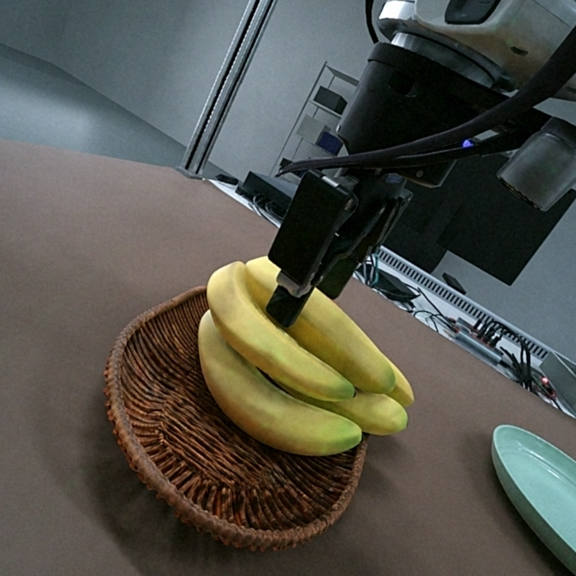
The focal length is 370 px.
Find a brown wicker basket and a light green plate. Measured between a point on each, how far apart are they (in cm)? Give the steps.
Brown wicker basket: at (296, 520), depth ≈ 21.9 cm
Light green plate: at (557, 488), depth ≈ 43.4 cm
Offset in the image plane ≈ 32.3 cm
Depth offset = 43.4 - 21.9 = 21.5 cm
Total distance = sqrt(offset in the image plane^2 + depth offset^2) = sqrt(32.3^2 + 21.5^2) = 38.8 cm
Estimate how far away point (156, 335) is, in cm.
29.4
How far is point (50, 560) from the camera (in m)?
0.166
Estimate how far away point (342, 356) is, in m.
0.269
